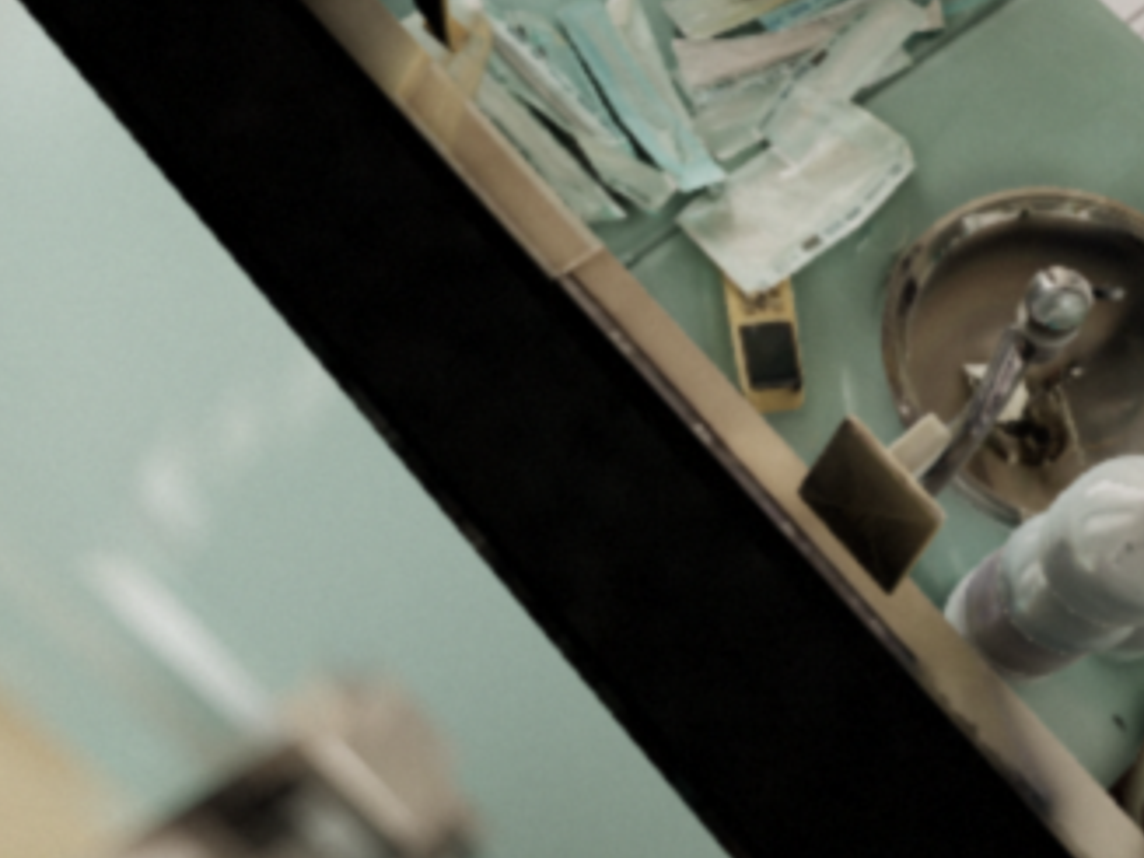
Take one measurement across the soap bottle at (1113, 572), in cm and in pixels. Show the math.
Actual span ≈ 8.1 cm
Edges: (1067, 487), (1143, 626)
Span in the image = √((1143 - 1067)² + (626 - 487)²) = 158 px
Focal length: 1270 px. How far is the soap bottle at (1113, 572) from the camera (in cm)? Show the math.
Depth = focal length · actual span / span in the image = 1270 · 8.1 / 158 = 65.1 cm
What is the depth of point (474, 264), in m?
1.759
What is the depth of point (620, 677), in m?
1.576
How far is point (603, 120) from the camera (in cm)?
93.5
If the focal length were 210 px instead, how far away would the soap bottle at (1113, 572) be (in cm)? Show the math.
Depth = focal length · actual span / span in the image = 210 · 8.1 / 158 = 10.8 cm
